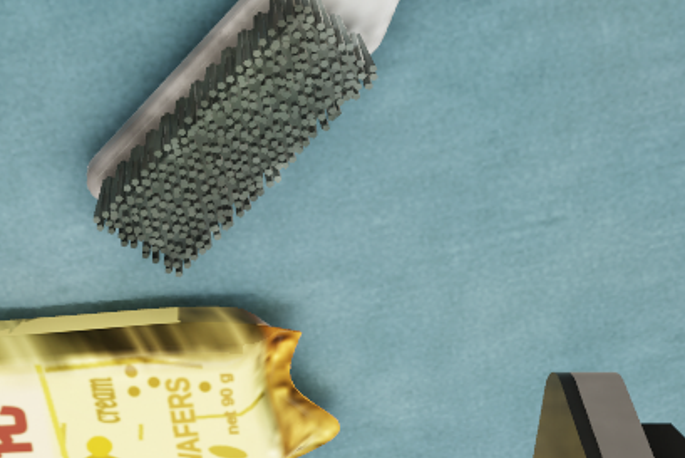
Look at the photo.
(1) Could you work out how far sideways the hand has to go to line up with the grey brush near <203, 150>? Measure in inches.
Solution: Right: 0.3 inches.
(2) What's the z-distance of the grey brush from the camera? Measure in inches.
Solution: About 15.0 inches.
(3) Give me the side offset to point <96, 386>, measured from the fingertips. Measure in inches.
Solution: Left: 0.9 inches.
(4) Estimate the distance between the camera and the yellow snack bag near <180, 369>. Measure in inches.
Solution: About 16.9 inches.
(5) left or right of the jaws: point <76, 150>
Solution: Left.
